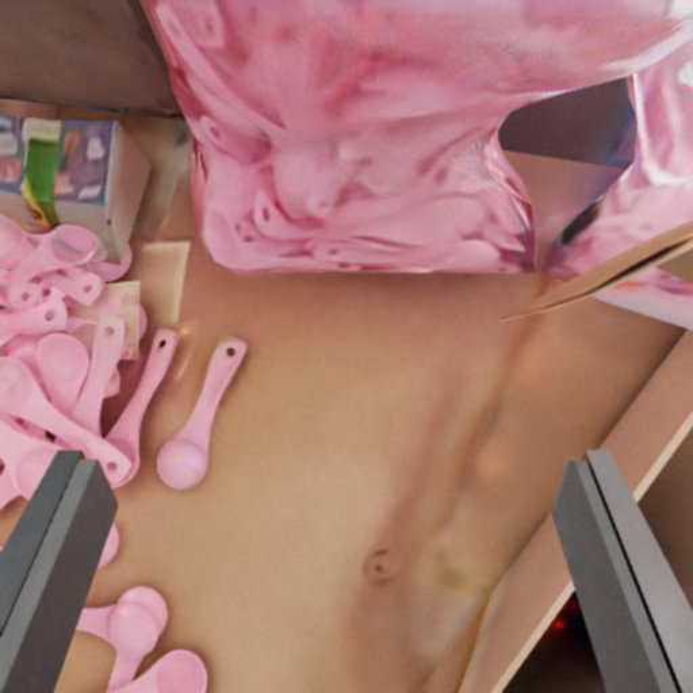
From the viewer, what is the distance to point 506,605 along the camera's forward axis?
0.338 m

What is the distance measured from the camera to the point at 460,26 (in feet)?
0.726

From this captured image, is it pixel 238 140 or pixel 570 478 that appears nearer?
pixel 570 478

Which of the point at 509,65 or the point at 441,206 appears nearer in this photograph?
the point at 509,65

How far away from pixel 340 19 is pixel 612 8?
10.1cm

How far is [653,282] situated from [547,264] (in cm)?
5.8

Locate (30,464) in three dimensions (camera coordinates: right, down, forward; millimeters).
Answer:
(-207, 78, 374)

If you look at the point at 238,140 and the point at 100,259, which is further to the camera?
the point at 100,259

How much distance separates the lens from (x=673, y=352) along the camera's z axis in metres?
0.382

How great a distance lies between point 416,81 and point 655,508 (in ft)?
0.997

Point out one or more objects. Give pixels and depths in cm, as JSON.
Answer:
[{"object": "small printed carton", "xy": [90, 203], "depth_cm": 37.4}, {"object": "loose pink spoon", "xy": [103, 370], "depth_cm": 38.0}]

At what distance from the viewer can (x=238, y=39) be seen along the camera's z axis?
8.98 inches

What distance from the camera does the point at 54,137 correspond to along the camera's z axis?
1.231ft

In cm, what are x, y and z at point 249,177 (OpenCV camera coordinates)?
(-5.5, -9.5, 32.4)

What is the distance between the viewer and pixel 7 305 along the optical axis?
1.309 feet

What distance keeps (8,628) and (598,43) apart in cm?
25.4

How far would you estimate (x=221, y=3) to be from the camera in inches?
8.62

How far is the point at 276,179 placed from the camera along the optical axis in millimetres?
310
